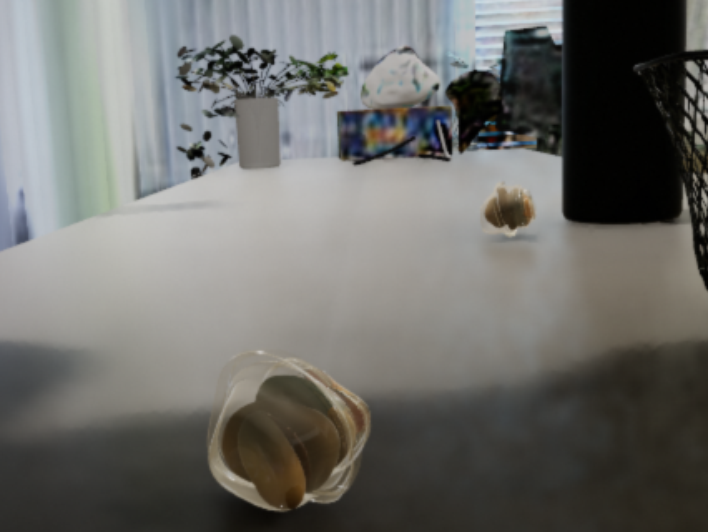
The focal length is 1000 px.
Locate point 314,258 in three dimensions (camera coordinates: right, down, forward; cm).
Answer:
(-2.6, -0.5, 66.1)

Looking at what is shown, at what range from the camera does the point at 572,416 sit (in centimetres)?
30.2

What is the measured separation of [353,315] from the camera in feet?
1.53

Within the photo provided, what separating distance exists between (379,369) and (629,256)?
0.30 metres

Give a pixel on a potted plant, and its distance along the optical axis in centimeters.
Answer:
[331,82], 190.8 centimeters

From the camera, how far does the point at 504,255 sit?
2.102 ft

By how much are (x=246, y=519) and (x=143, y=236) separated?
62.5 cm

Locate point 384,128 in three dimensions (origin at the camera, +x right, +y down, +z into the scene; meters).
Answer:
(0.062, -0.279, 2.056)

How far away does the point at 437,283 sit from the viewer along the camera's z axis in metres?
0.55

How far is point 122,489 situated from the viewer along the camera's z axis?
252 millimetres

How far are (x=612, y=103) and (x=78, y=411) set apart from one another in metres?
0.54

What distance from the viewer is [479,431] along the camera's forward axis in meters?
0.29

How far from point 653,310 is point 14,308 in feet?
1.05

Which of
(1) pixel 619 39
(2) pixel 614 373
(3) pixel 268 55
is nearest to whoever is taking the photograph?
(2) pixel 614 373

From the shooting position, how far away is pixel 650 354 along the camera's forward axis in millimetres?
373

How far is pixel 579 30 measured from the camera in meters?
0.77

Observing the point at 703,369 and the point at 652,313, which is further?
the point at 652,313

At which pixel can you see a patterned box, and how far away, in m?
[378, 138], 2.058 m

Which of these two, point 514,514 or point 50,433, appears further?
point 50,433
